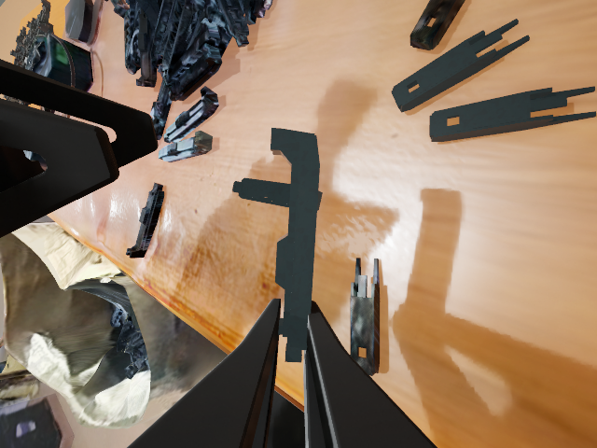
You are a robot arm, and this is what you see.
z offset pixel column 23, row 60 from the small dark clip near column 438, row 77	0.46 m.
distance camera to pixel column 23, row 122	0.07 m.
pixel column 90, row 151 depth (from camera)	0.08 m.
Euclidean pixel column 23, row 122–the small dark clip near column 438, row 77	0.16 m.
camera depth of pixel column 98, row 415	0.41 m.
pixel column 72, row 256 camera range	0.42 m.
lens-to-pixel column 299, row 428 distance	0.54 m.
